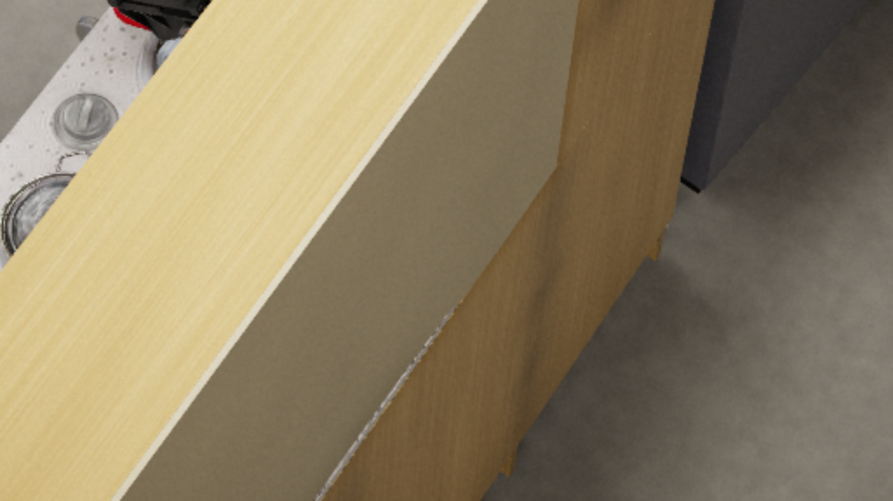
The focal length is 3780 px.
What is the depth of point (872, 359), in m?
3.69
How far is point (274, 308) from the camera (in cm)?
252.4
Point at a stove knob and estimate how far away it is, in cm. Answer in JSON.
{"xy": [82, 108], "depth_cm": 306.6}
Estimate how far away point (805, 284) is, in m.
3.73
